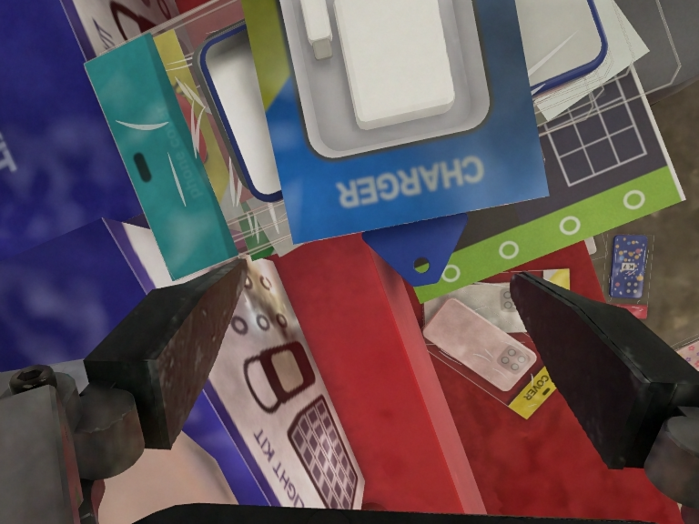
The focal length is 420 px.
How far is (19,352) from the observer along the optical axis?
22.7 cm

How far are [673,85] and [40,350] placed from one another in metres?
1.036

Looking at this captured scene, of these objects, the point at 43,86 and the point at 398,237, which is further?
the point at 43,86

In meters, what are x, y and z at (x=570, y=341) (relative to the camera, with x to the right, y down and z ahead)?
(0.049, 0.018, 0.094)

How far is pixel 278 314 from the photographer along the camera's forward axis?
38.0 centimetres

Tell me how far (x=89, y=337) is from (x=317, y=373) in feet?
0.764

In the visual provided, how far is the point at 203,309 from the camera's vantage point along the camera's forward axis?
9.2 cm

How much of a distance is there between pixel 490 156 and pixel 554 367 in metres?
0.076

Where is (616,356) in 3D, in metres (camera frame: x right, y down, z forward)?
(0.049, 0.017, 0.078)

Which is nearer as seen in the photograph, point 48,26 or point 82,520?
point 82,520

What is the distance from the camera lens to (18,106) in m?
0.229

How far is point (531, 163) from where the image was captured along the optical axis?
143mm

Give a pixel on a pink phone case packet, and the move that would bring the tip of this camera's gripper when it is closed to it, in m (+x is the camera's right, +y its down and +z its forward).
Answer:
(521, 389), offset (0.250, 0.192, 0.500)

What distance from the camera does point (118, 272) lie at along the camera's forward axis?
212mm

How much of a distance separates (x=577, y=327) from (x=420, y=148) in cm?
8.1

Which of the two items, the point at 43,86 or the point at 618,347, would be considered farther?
the point at 43,86

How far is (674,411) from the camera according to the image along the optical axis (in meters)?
0.073

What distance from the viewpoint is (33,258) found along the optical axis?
0.212 meters
